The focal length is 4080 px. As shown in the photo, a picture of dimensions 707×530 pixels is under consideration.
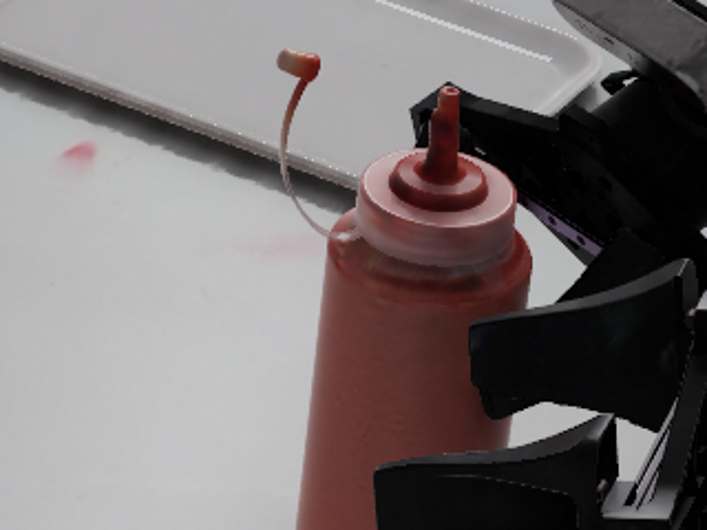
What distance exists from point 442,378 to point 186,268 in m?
0.300

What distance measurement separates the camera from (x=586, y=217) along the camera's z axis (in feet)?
4.735

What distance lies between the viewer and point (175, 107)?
173.2 centimetres

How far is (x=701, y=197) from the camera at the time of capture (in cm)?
141.6

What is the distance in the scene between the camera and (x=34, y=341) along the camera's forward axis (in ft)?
5.176

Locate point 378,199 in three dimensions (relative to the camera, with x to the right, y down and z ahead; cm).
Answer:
(0.8, -2.2, 135.2)

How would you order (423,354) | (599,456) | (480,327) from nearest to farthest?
(599,456) < (480,327) < (423,354)

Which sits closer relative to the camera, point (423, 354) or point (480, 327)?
point (480, 327)

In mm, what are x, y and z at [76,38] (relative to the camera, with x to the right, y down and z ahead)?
(-122, -100, 1798)

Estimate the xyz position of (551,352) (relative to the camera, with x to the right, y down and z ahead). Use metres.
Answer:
(0.061, 0.027, 1.264)

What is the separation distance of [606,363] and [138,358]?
0.355 metres

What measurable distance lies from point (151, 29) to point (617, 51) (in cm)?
46.5

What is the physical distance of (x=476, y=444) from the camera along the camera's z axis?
4.541 ft

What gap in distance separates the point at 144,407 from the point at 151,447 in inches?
1.09

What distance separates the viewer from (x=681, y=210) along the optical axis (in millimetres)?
1412

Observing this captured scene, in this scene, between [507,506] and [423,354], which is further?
[423,354]

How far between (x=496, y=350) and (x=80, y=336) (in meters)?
0.351

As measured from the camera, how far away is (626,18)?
137.0 centimetres

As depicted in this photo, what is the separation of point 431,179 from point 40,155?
38.9 centimetres

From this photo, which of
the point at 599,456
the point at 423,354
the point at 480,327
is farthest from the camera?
the point at 423,354

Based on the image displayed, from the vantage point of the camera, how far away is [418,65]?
1823mm

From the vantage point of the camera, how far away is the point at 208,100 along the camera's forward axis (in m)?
1.764

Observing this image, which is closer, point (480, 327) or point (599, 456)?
point (599, 456)
